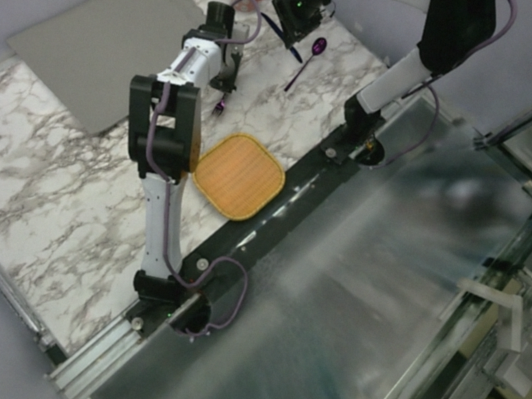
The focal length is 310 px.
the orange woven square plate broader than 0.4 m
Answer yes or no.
no
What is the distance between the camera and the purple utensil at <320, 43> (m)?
About 0.912 m from the camera.
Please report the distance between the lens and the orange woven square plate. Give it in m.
0.793 m from the camera.
